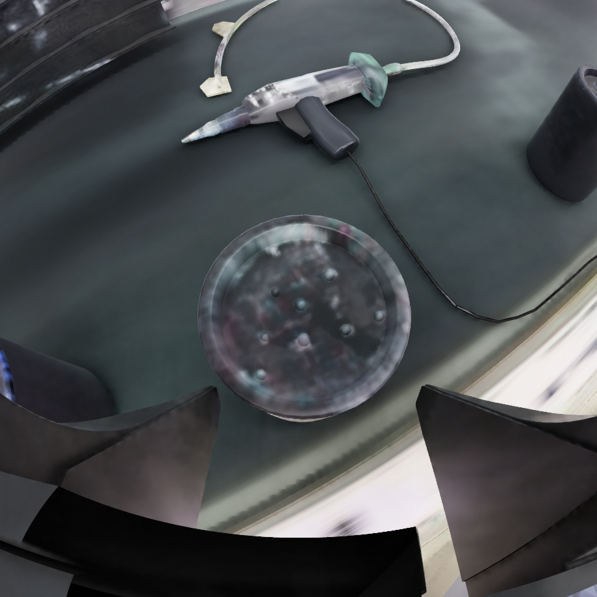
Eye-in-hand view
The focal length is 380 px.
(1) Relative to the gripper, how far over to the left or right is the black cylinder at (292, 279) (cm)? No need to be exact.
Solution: The lateral offset of the black cylinder at (292, 279) from the gripper fingertips is 1 cm to the left.
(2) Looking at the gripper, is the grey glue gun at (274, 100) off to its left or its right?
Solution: From the hand's current position, the grey glue gun at (274, 100) is to the left.
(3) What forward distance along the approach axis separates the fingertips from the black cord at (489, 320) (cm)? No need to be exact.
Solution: Along the tool axis, the black cord at (489, 320) sits beyond the tool tip by 8 cm.
